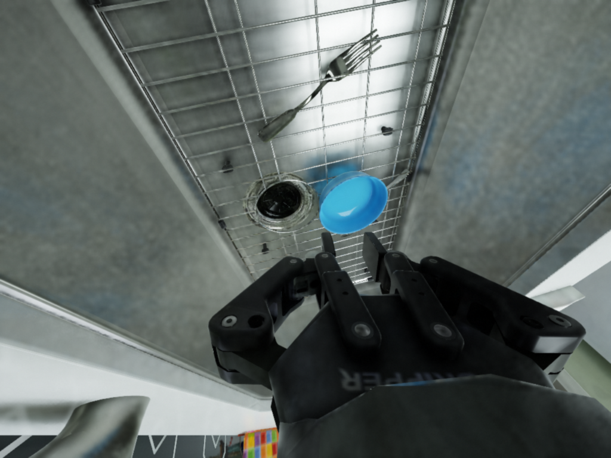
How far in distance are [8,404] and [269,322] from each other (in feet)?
0.726

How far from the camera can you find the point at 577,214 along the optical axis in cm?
19.9

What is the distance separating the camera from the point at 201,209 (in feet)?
1.105

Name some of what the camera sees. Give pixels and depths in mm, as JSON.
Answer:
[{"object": "fork", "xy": [332, 70], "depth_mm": 246}, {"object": "blue bowl", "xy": [348, 210], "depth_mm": 396}, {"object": "sink grid rack", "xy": [386, 130], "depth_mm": 310}]

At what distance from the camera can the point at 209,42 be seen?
22.1 centimetres

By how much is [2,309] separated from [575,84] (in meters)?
0.418

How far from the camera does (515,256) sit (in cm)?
26.5

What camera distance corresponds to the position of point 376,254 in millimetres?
133

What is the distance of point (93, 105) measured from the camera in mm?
178

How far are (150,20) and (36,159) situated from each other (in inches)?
6.85

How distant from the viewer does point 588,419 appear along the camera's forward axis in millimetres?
31

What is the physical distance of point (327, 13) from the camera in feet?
0.689

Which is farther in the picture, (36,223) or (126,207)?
(126,207)

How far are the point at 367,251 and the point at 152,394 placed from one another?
0.241 meters

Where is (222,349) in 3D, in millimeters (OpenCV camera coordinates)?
(-30, 43, 75)

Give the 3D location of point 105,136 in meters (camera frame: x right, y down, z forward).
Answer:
(-0.174, -0.081, 0.183)

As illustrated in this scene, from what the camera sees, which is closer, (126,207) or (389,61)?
(126,207)

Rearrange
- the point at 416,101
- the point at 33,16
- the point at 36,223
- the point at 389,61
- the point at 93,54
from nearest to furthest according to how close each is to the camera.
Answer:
the point at 36,223 < the point at 33,16 < the point at 93,54 < the point at 389,61 < the point at 416,101
